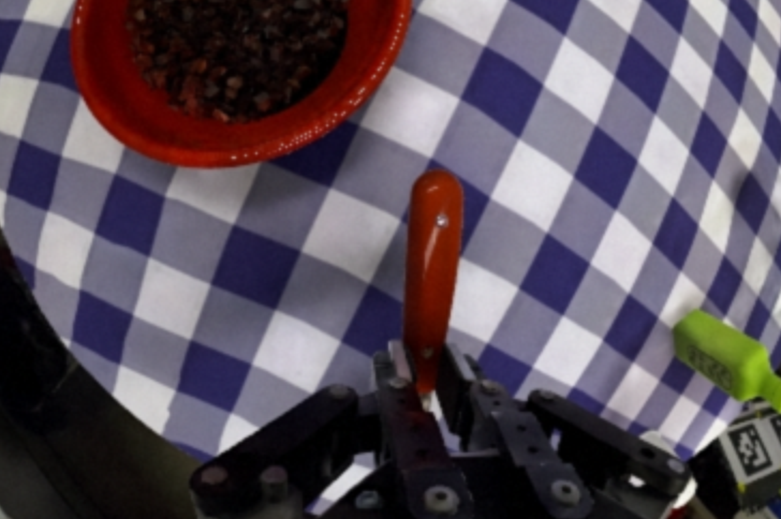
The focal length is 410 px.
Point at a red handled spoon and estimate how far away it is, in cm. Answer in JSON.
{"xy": [423, 271], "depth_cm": 14.4}
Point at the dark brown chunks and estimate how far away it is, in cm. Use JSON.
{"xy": [209, 71], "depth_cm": 18.0}
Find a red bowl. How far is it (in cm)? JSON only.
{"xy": [189, 142], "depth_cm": 17.2}
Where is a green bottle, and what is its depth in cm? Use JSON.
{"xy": [717, 359], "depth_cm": 20.0}
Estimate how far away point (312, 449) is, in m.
0.099
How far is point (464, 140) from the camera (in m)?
0.211
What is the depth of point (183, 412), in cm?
27.1
